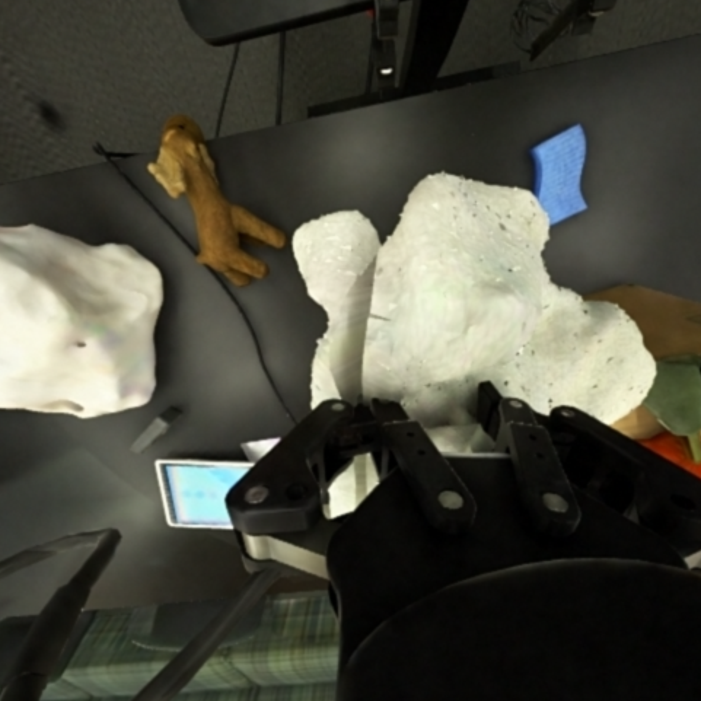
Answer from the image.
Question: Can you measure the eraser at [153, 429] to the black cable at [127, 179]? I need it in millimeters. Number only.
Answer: 449

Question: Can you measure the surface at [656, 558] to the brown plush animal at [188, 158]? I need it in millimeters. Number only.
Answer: 577

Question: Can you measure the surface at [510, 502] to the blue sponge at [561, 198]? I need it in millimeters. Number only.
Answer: 556

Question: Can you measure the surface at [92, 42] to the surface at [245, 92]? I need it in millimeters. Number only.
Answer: 437

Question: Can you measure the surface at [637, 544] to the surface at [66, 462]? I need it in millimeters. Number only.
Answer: 1107

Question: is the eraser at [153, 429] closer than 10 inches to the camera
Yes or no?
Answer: No.

